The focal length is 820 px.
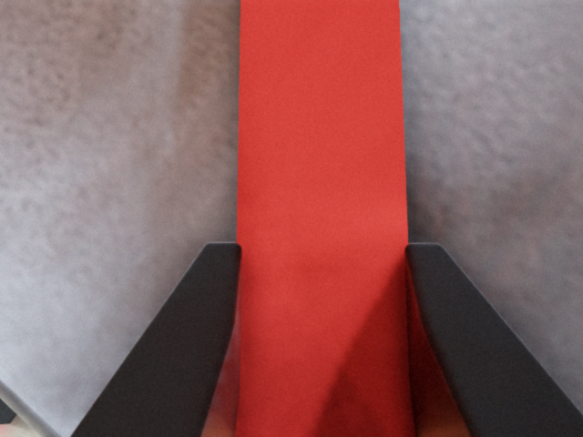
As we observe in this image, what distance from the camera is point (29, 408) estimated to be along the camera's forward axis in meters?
0.12

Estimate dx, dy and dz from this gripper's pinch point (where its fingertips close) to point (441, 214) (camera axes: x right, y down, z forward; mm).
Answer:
(19, -7, 20)

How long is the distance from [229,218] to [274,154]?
0.100ft

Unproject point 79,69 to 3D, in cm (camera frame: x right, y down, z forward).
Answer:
(-3.4, -2.4, 13.2)

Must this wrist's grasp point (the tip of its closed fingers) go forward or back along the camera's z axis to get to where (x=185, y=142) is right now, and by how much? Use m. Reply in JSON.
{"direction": "forward", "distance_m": 0.030}

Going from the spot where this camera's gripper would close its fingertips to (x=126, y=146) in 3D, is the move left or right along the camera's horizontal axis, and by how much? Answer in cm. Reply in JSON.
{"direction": "left", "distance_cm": 2.8}

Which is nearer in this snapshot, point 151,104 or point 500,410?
point 500,410

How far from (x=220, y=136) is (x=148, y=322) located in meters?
0.03

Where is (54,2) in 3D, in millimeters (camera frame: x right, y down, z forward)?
(-39, -36, 135)

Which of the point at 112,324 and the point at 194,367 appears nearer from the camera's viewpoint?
the point at 194,367

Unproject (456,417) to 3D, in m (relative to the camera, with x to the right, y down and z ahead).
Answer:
(0.014, 0.017, 0.069)

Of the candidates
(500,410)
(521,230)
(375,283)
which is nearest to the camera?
(500,410)

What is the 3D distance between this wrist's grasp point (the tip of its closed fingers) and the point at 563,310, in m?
0.04

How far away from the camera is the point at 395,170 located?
0.09 m

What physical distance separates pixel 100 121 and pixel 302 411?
6.4 centimetres

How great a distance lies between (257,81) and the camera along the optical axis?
9.5cm

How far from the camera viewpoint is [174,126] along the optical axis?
126 millimetres

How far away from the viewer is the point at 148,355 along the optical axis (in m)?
0.07

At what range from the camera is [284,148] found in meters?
0.09

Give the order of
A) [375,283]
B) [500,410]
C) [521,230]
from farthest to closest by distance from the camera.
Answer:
[521,230] → [375,283] → [500,410]

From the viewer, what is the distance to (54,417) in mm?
120

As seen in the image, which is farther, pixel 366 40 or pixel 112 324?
pixel 112 324

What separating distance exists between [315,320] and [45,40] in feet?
0.25

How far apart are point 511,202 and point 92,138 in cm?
6.4

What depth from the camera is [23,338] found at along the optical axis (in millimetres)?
124

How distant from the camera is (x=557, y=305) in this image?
109mm
